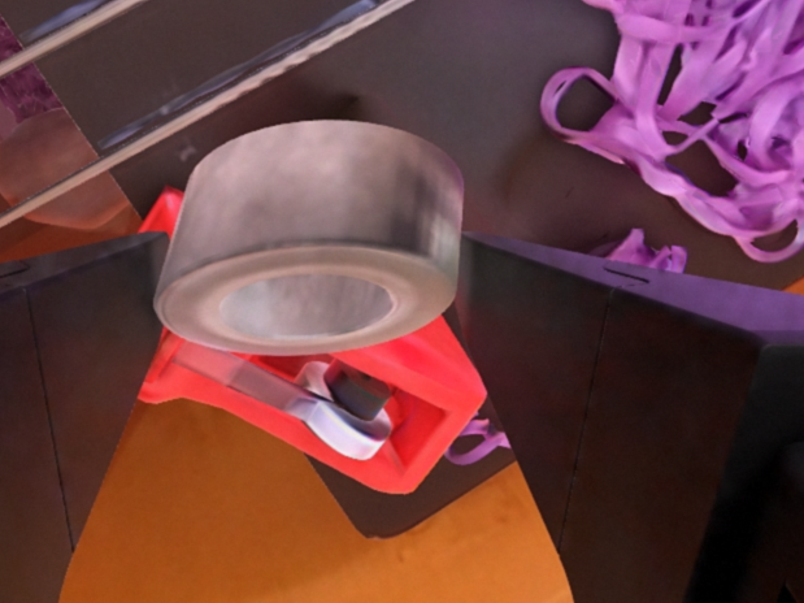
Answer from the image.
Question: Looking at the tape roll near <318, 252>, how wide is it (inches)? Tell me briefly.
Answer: Width-wise, the tape roll near <318, 252> comes in at 1.7 in.

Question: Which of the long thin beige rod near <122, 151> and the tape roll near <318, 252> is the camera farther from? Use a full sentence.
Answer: Between the tape roll near <318, 252> and the long thin beige rod near <122, 151>, the one that lies farther from the camera is the long thin beige rod.

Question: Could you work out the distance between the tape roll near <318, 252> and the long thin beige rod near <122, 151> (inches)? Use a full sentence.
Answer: The straight-line distance between the tape roll near <318, 252> and the long thin beige rod near <122, 151> is 7.6 in.

